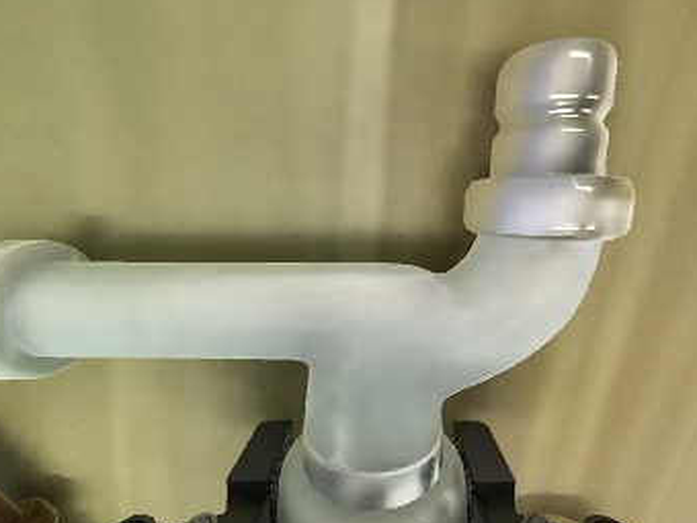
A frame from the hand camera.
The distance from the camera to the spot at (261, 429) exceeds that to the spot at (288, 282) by 0.8 inches.
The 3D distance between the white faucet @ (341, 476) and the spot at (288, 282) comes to 1.3 inches.
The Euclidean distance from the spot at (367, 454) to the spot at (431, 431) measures 0.5 inches.
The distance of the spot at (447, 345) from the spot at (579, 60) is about 1.7 inches.
